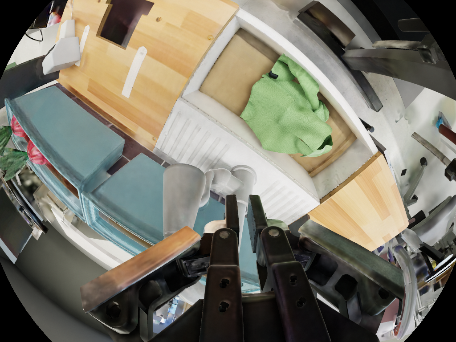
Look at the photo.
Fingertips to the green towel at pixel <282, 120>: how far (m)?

0.191 metres

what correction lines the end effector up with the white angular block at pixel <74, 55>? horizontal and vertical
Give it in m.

left by 0.307 metres, up by 0.213 metres

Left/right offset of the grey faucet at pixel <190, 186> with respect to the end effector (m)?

left by 0.039 metres

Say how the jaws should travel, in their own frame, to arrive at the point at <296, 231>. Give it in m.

right by 0.134 metres, down by 0.167 metres, forward by 0.150 metres

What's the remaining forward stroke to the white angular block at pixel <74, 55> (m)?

0.138 metres

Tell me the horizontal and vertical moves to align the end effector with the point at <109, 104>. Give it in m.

left by 0.236 metres, up by 0.095 metres

